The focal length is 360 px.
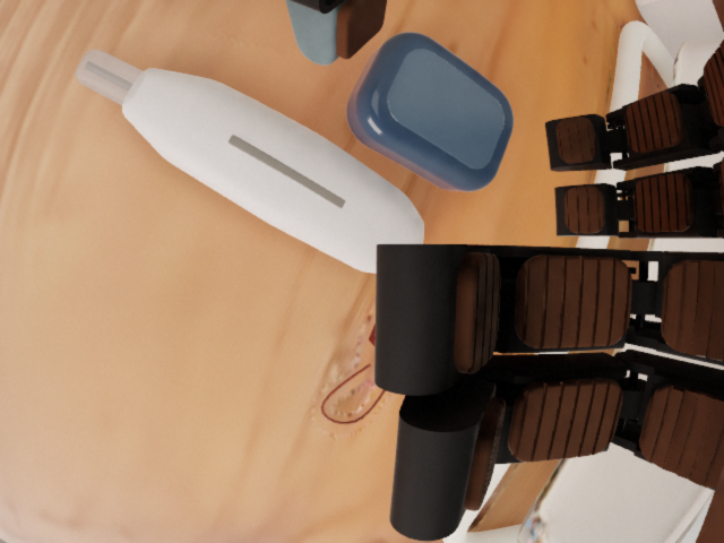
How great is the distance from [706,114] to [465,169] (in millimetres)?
88

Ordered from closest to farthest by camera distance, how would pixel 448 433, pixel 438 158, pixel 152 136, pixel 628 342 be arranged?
pixel 448 433
pixel 628 342
pixel 152 136
pixel 438 158

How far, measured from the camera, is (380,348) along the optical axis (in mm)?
47

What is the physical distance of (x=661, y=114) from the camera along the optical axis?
0.251 feet

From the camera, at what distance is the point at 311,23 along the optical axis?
0.236ft

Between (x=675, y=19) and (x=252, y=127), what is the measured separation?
0.32 m

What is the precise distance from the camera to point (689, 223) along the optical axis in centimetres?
7.3

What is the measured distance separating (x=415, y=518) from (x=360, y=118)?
111mm

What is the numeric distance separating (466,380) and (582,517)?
0.543 ft

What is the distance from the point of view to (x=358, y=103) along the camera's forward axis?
11.1 cm

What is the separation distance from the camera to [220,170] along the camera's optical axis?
0.11 metres

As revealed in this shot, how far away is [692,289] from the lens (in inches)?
1.82

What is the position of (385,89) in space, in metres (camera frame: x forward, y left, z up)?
(0.108, -0.008, 0.060)

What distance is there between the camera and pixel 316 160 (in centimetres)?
11.4

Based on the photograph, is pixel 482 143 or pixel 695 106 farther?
pixel 482 143

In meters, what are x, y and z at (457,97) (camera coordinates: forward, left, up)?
(0.117, -0.035, 0.063)

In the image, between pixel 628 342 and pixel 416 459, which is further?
pixel 628 342
